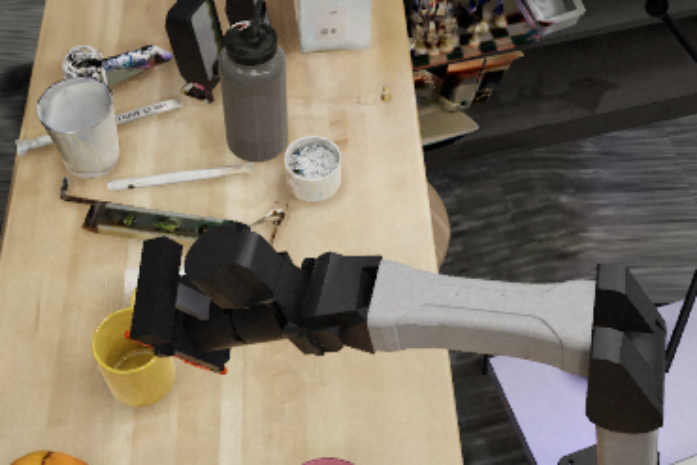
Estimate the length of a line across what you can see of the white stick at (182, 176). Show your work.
Physical span ≈ 20.9 cm
Edges: (107, 186), (253, 167)
Span in the image = sqrt((253 - 107)^2 + (186 - 167)^2) = 147 px
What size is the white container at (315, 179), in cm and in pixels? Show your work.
Physical span ≈ 9.4 cm
Edges: (312, 136), (312, 200)
Span in the image = 200 - 136 = 64 px
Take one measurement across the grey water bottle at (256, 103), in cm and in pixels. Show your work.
Physical span ≈ 9.0 cm
Edges: (222, 105), (288, 102)
Span in the image = sqrt((288 - 222)^2 + (105 - 102)^2) = 66 px
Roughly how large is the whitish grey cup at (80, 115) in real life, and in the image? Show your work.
Physical span ≈ 14.8 cm
Edges: (62, 79), (109, 172)
Span in the image = sqrt((109 - 62)^2 + (172 - 79)^2) = 104 px
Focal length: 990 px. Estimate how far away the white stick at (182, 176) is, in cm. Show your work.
Depth = focal length * physical span / span in the image = 990 * 20.9 / 147 = 140.8 cm
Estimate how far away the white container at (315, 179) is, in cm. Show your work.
Depth = focal length * physical span / span in the image = 990 * 9.4 / 64 = 145.4 cm
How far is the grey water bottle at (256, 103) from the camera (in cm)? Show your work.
Depth = focal length * physical span / span in the image = 990 * 9.0 / 66 = 135.0 cm
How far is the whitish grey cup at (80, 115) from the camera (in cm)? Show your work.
Depth = focal length * physical span / span in the image = 990 * 14.8 / 104 = 140.9 cm
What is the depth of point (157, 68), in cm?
155.7
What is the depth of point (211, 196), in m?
1.405
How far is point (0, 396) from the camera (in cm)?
122.1
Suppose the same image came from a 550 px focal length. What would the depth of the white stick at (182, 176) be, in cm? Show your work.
Depth = focal length * physical span / span in the image = 550 * 20.9 / 147 = 78.2 cm
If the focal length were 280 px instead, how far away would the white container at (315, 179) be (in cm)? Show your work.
Depth = focal length * physical span / span in the image = 280 * 9.4 / 64 = 41.1 cm
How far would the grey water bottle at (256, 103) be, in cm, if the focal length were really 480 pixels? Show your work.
Depth = focal length * physical span / span in the image = 480 * 9.0 / 66 = 65.5 cm
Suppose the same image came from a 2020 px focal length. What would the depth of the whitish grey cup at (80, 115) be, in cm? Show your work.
Depth = focal length * physical span / span in the image = 2020 * 14.8 / 104 = 287.5 cm
